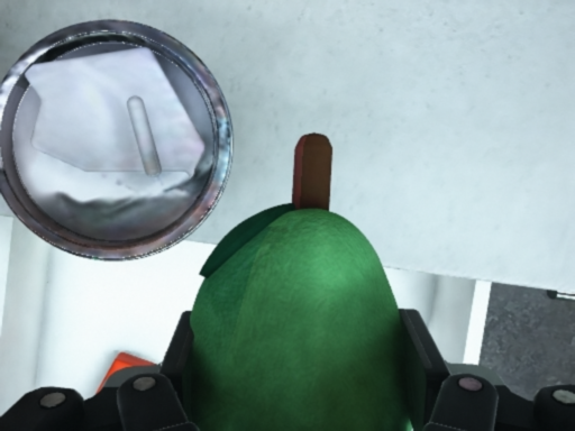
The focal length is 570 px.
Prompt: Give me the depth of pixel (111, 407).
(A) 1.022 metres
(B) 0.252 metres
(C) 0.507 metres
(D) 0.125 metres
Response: D

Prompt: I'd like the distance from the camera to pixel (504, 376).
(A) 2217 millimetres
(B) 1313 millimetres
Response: B

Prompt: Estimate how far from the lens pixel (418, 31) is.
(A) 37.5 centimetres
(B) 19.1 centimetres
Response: A

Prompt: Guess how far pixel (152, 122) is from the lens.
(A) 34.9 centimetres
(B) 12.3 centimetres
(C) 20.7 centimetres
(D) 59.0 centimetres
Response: C

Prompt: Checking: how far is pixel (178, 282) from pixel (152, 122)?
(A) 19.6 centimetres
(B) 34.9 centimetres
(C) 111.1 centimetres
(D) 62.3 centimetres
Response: B

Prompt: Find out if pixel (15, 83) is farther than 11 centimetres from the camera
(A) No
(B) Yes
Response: B

